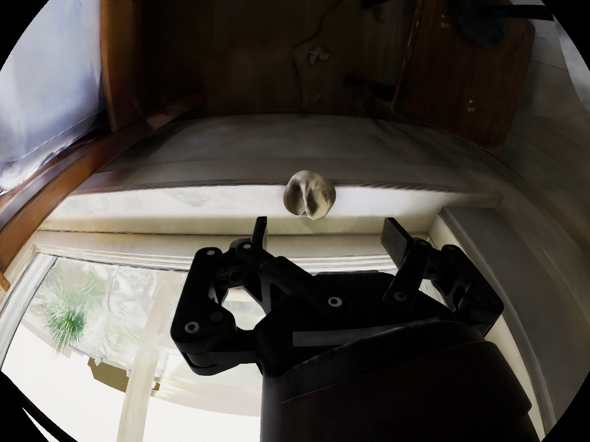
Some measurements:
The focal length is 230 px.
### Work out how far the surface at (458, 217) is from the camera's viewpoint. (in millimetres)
approx. 283 mm

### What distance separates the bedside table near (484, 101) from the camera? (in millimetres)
approx. 340 mm

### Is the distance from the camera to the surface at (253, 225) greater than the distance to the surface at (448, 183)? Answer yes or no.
no

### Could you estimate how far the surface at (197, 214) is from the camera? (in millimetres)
approx. 305 mm

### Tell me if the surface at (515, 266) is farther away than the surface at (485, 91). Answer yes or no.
no

